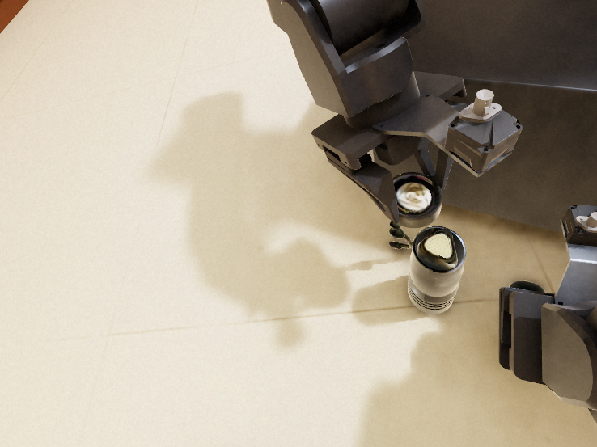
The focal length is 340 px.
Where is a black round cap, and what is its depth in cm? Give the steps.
Pixel: (411, 186)
Edges: (416, 172), (421, 227)
Apparent size = √((421 − 416)² + (227 − 172)²) = 55 px
True size ≈ 5.0 cm
Distance from the camera = focal length × true size ÷ apparent size = 340 × 5.0 ÷ 55 = 30.9 cm
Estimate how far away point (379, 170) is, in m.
0.25
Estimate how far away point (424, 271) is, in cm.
32.9
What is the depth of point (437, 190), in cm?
29.9
